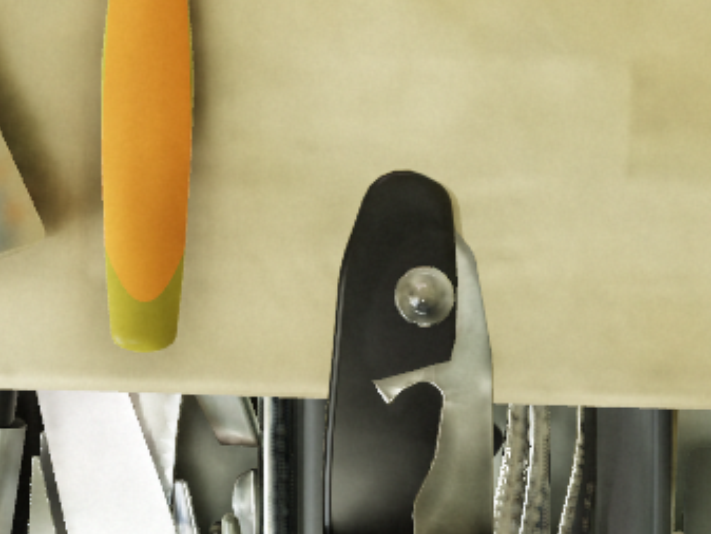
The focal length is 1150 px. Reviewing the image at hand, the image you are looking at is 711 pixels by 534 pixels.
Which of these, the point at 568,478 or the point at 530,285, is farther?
the point at 568,478

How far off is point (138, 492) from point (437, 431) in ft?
0.868

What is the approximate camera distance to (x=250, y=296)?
22.5 centimetres

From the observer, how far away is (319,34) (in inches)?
8.84

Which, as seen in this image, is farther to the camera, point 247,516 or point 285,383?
point 247,516

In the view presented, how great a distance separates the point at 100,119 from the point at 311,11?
46 mm

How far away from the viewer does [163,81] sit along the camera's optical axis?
0.705 feet

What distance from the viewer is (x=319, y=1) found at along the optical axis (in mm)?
224

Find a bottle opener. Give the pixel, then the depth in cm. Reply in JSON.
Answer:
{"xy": [387, 463], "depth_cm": 14.8}

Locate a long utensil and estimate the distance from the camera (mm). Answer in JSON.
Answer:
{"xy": [3, 463], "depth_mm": 378}

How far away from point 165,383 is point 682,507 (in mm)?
253

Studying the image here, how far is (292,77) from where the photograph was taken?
0.225 meters

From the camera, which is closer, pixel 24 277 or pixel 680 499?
pixel 24 277

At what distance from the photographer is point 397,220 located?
5.77 inches

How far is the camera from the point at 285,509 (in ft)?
1.299

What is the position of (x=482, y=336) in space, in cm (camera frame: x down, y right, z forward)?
(0.9, 1.6, 14.6)

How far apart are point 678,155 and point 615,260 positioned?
0.024 metres

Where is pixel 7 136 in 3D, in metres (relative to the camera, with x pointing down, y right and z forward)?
(-0.025, -0.067, 0.227)

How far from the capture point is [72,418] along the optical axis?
389mm
